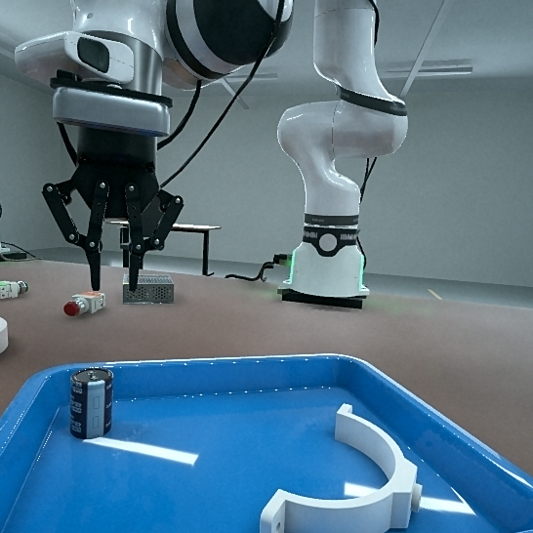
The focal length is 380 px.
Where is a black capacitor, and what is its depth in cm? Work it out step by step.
Pixel: (86, 386)
Opposite edges: (90, 439), (92, 368)
Apparent size = √((92 - 90)² + (439 - 368)²) = 71 px
Physical size ≈ 5.4 cm
Depth = focal length × physical size / apparent size = 380 × 5.4 / 71 = 28.9 cm
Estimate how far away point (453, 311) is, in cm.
82.4
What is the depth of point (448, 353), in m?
0.553
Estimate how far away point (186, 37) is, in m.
0.377
